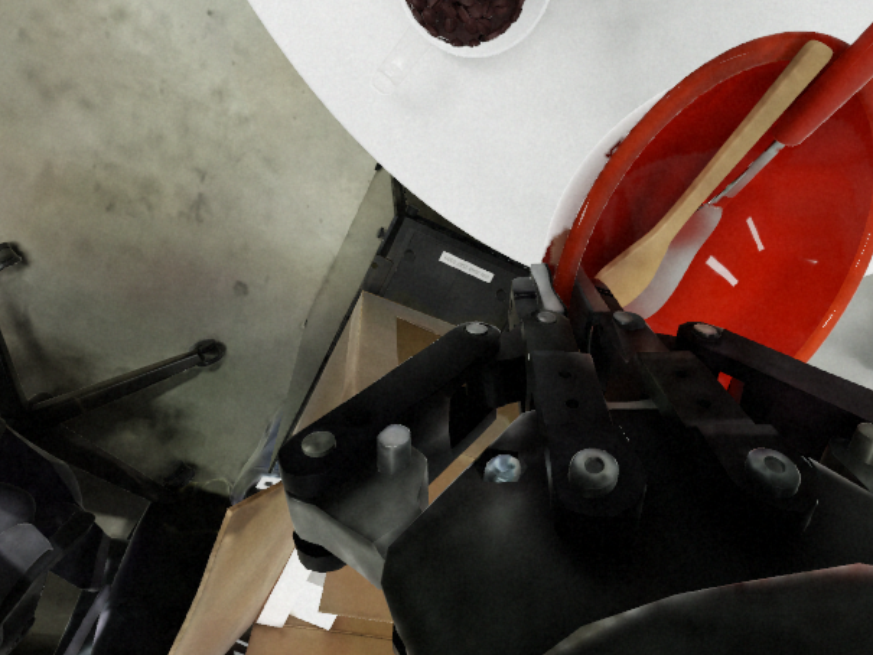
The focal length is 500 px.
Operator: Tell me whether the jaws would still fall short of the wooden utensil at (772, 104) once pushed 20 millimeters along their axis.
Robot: No
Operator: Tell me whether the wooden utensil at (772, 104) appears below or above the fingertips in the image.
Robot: Above
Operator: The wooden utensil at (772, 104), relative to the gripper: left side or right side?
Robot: Right
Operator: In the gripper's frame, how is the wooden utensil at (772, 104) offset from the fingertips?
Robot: Right by 68 millimeters, up by 59 millimeters, forward by 9 millimeters
